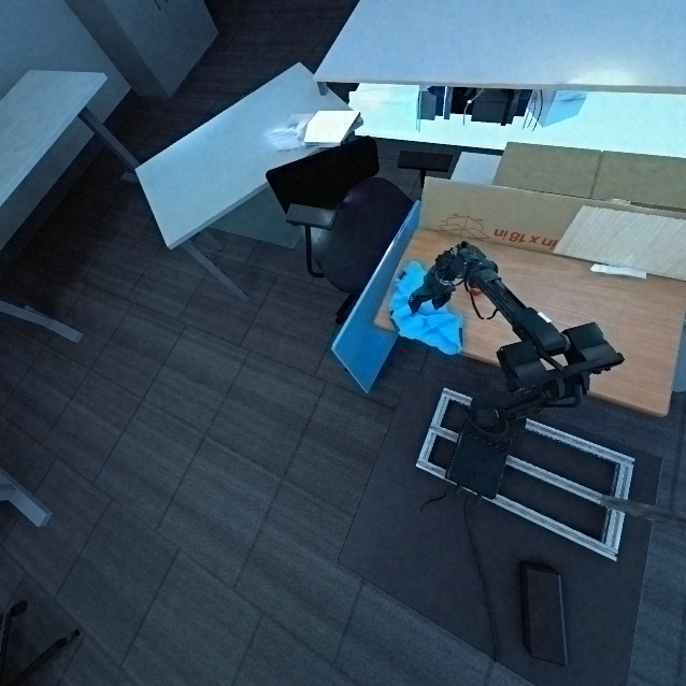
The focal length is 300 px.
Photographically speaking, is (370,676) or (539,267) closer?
(539,267)

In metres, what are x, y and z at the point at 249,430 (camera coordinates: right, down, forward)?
(-0.480, 0.453, 1.554)

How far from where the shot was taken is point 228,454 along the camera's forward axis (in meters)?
1.537

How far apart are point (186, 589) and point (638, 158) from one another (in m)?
2.284

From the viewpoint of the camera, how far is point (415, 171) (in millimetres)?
1887

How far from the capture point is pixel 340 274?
1.228m

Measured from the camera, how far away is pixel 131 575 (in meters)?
1.440

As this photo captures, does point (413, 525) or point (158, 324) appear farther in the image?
point (158, 324)

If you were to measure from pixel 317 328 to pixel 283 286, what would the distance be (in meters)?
0.371

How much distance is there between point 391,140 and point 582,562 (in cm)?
230.2

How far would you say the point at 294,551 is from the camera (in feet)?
4.343

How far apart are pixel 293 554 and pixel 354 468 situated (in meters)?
0.449

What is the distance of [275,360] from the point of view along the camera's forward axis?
5.436ft

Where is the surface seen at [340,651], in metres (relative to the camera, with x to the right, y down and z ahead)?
(-0.010, 1.202, 1.172)

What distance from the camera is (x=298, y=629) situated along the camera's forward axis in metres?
1.225

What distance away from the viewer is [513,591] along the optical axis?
1.929ft

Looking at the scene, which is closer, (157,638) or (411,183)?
(157,638)
